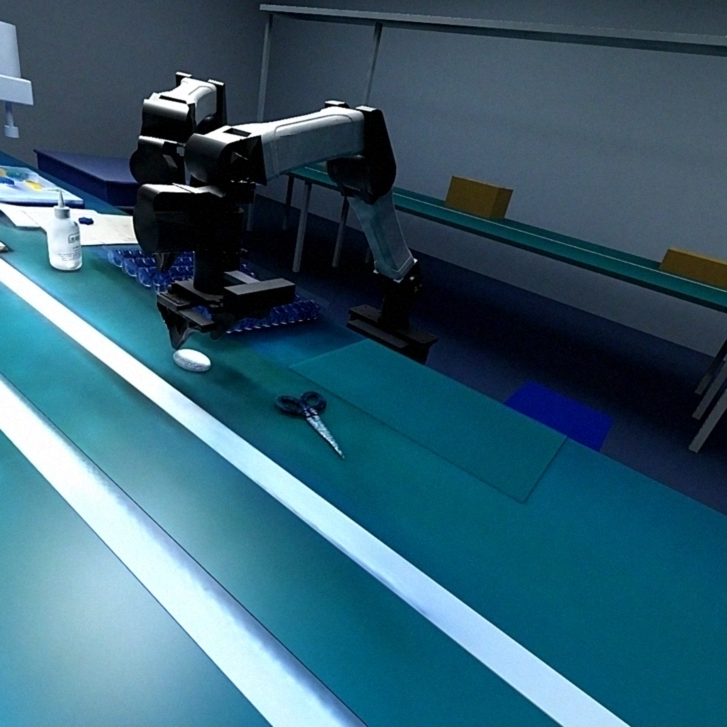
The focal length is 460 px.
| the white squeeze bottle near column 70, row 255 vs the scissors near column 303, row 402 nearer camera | the scissors |
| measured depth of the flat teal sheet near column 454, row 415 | 705 millimeters |
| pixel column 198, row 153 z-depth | 512 millimeters |
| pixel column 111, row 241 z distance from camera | 1104 millimeters |
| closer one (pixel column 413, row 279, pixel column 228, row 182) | pixel column 228, row 182 |
